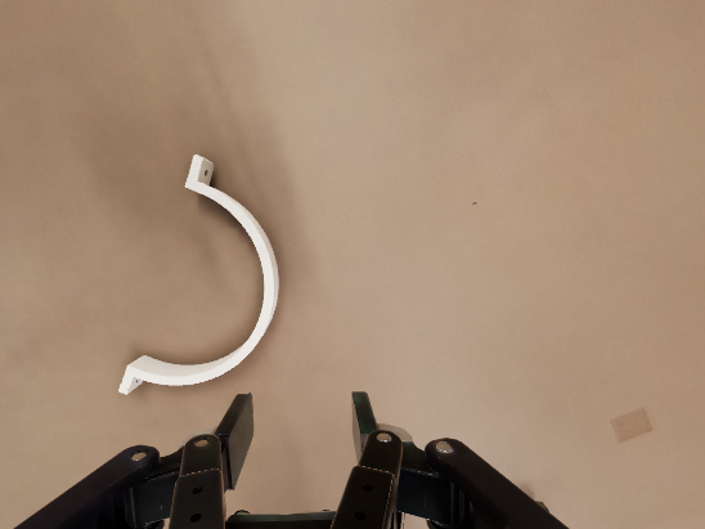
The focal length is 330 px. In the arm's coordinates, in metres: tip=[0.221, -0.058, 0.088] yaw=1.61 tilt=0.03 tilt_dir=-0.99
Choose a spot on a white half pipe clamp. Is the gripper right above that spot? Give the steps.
White half pipe clamp: at (144, 372)
Where the gripper would land: (315, 339)
Offset right in the image ~ -0.134 m
Offset up in the image ~ -0.016 m
Image right, in the arm's axes = (cos(yaw), sin(yaw)) = (cos(1.61), sin(1.61)) = (-0.039, 0.999)
Image up, in the arm's axes = (-sin(yaw), cos(yaw)) = (-0.999, -0.039)
Move = offset right * image right + offset up * image up = -0.134 * (-0.039, 0.999) + (-0.016) * (-0.999, -0.039) = (0.021, -0.133) m
Goal = tip + move = (0.221, -0.058) + (0.021, -0.133) = (0.242, -0.191) m
Distance to move = sqrt(0.021**2 + (-0.133)**2) = 0.135 m
Lined up (within 0.02 m)? 0.135 >= 0.02, so no
